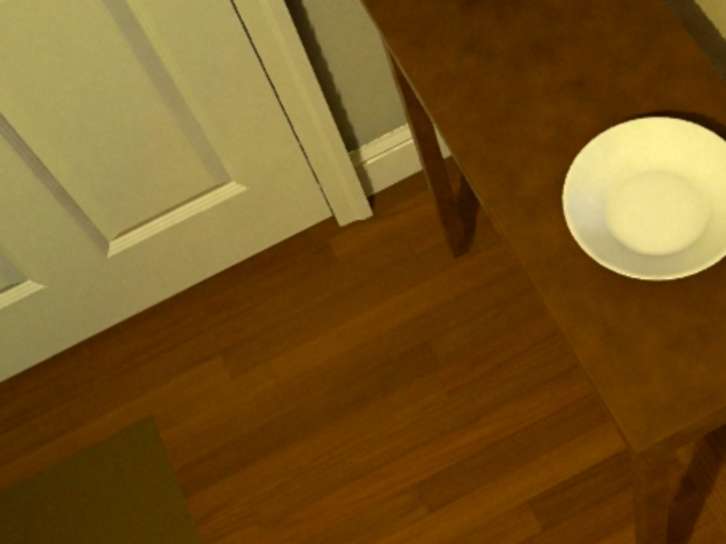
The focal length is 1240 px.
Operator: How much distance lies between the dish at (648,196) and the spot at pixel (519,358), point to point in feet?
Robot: 2.7
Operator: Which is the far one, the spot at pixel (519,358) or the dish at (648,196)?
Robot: spot at pixel (519,358)
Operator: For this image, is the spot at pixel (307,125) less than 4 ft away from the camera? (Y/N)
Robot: N
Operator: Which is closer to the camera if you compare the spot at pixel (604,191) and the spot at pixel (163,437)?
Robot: spot at pixel (604,191)
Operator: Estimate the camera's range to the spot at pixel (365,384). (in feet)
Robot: 6.6
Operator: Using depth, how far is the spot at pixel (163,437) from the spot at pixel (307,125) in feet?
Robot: 1.9
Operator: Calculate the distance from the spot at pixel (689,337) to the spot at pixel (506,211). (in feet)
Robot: 0.7
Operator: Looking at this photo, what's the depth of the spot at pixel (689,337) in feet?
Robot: 3.7
